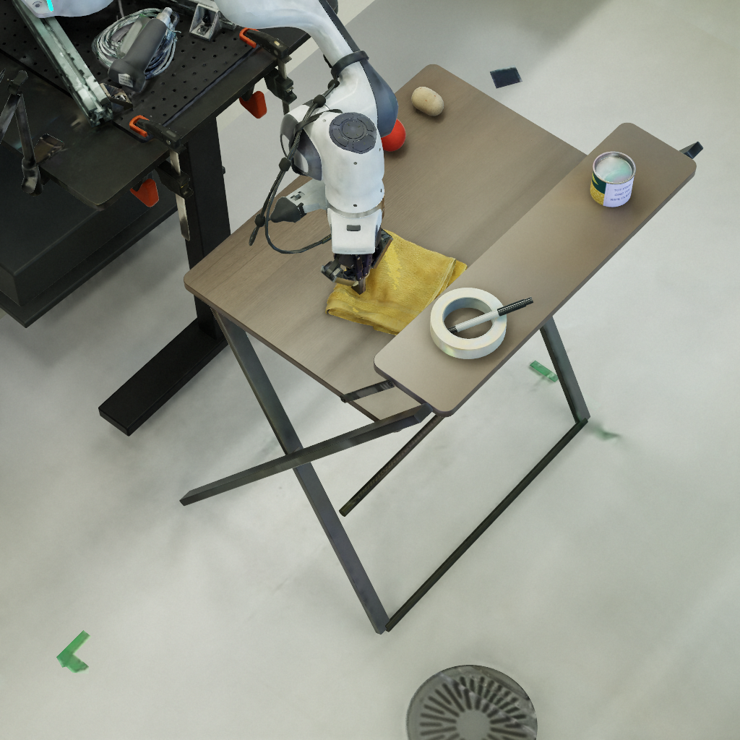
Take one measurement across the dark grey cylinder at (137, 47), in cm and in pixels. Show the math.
Actual size ≈ 12.7 cm
Endpoints: (122, 85), (150, 18)
Size in pixels = √((150 - 122)² + (85 - 18)²) = 73 px
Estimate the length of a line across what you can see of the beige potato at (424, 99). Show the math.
Actual size ≈ 5.9 cm
Endpoints: (412, 93), (442, 108)
Size in pixels = √((442 - 412)² + (108 - 93)²) = 34 px
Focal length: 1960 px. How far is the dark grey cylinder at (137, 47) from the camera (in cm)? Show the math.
Distance from the camera = focal length × actual size / size in pixels = 1960 × 12.7 / 73 = 341.0 cm
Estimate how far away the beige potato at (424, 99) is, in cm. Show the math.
Distance from the camera = focal length × actual size / size in pixels = 1960 × 5.9 / 34 = 340.1 cm
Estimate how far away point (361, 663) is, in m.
3.507
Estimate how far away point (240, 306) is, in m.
3.082
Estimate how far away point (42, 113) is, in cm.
324.1
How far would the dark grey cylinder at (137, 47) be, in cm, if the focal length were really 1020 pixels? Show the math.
Distance from the camera = focal length × actual size / size in pixels = 1020 × 12.7 / 73 = 177.5 cm
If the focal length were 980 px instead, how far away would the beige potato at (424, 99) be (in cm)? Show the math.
Distance from the camera = focal length × actual size / size in pixels = 980 × 5.9 / 34 = 170.1 cm
